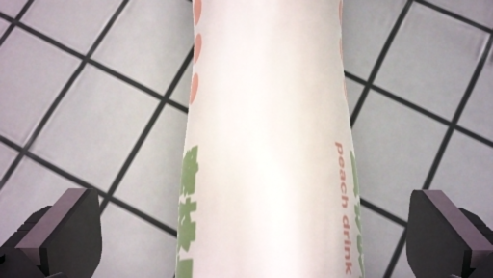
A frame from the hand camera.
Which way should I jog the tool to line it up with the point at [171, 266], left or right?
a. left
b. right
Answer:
a.
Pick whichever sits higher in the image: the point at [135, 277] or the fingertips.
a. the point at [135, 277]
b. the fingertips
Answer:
b.
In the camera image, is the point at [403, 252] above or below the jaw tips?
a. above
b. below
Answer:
b.
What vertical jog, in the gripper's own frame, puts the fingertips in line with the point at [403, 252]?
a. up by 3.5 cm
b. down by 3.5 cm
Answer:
b.
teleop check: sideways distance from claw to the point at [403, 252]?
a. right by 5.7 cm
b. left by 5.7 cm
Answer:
a.
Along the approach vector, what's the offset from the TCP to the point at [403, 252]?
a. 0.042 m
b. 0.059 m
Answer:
a.
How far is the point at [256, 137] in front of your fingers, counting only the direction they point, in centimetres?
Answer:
0.8 cm.
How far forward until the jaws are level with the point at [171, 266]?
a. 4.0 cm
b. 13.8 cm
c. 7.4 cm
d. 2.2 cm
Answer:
a.
